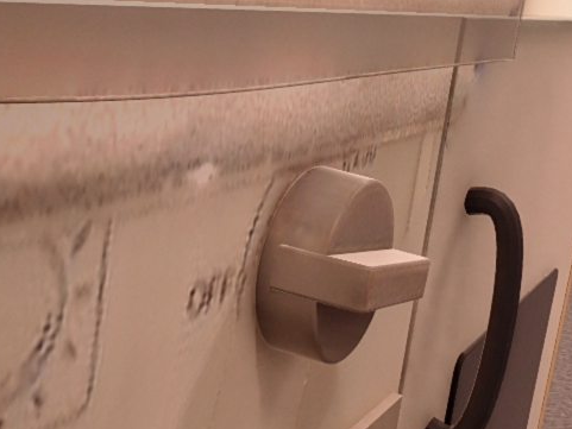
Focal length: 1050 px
### how about the oven knob at (303, 296), is it farther than 15 cm from the camera
Yes.

### am i right that the point at (426, 338) is further from camera than the point at (530, 172)
No.

### Compute the depth of the point at (10, 190) in camera coordinates. (Unit: centimeters)
13.7 cm.

### For this photo, is the point at (527, 272) or the point at (133, 228) closer to the camera?
The point at (133, 228).

### What's the distance from my viewpoint to the point at (379, 311), in centimeters?
28.1 cm.

### Find the depth of the point at (462, 100). (Unit: centimeters)
30.5 cm.

